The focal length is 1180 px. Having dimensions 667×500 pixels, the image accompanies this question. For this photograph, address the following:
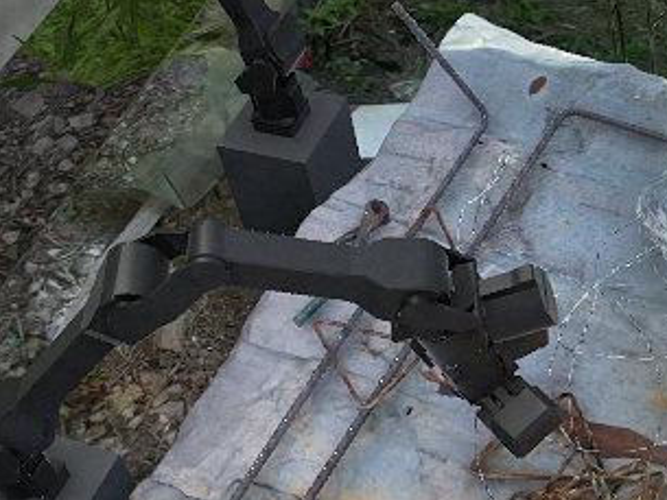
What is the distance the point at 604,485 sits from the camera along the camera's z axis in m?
1.146

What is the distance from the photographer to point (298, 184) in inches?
64.44

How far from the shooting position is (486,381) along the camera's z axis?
1.125m

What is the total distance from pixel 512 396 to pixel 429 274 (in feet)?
0.631

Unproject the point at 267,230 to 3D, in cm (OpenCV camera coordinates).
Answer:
(-9.6, -2.9, 175.1)

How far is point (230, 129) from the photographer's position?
1669mm

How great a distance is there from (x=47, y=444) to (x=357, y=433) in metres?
0.316

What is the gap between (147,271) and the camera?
104.3cm

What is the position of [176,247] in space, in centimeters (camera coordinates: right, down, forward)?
(-14.1, -0.2, 107.4)

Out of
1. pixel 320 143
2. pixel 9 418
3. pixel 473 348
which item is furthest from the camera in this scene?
pixel 320 143

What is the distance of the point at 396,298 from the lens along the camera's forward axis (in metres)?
1.020

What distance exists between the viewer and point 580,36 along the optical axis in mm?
3017

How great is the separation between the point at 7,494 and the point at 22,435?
12.3cm

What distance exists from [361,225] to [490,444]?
348 mm

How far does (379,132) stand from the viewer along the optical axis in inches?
108.13

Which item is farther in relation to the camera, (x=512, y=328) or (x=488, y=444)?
(x=488, y=444)

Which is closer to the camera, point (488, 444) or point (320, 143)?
point (488, 444)
